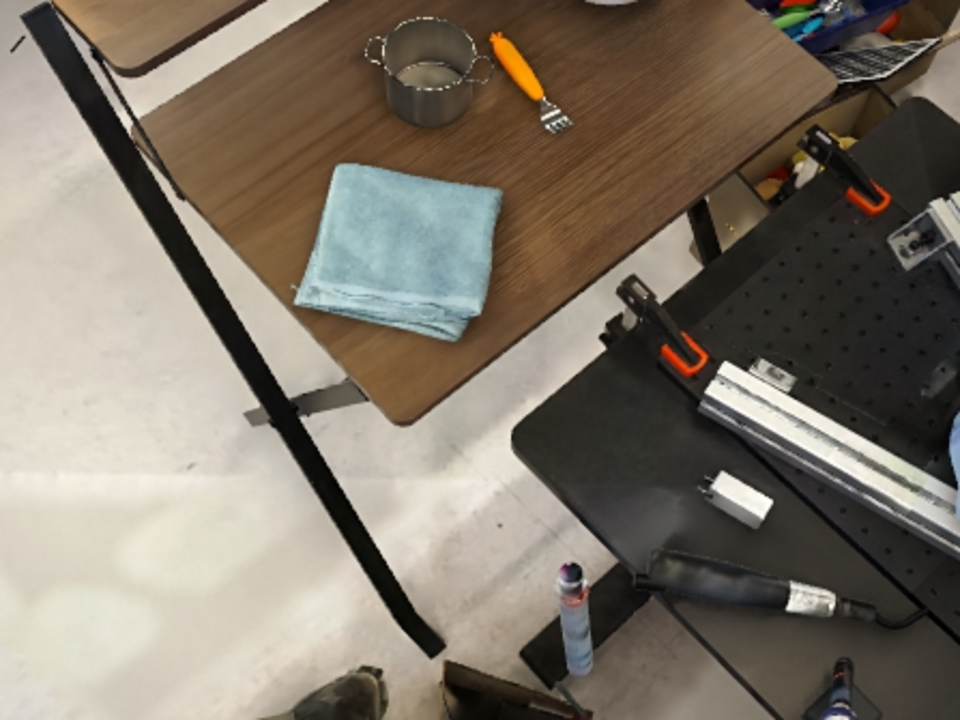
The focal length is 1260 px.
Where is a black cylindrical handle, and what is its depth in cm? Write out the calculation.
Pixel: (714, 581)
Endpoints: (646, 568), (876, 604)
Apparent span = √((876 − 646)² + (604 − 568)²) = 233 px
Physical span ≈ 19.8 cm
Distance from the camera = focal length × physical span ÷ apparent span = 1260 × 19.8 ÷ 233 = 107.1 cm
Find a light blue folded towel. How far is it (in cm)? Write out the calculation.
Pixel: (437, 256)
Endpoints: (317, 228), (491, 269)
Apparent span = √((491 − 317)² + (269 − 228)²) = 179 px
Physical span ≈ 17.6 cm
Distance from the camera = focal length × physical span ÷ apparent span = 1260 × 17.6 ÷ 179 = 123.9 cm
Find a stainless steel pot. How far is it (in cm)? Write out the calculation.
Pixel: (443, 54)
Endpoints: (408, 21), (457, 120)
Apparent span = √((457 − 408)² + (120 − 21)²) = 110 px
Physical span ≈ 11.2 cm
Distance from the camera = focal length × physical span ÷ apparent span = 1260 × 11.2 ÷ 110 = 128.3 cm
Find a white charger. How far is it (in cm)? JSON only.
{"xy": [731, 493], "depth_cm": 109.8}
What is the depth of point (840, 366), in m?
1.17
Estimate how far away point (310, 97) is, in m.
1.34
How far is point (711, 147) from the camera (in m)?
1.33
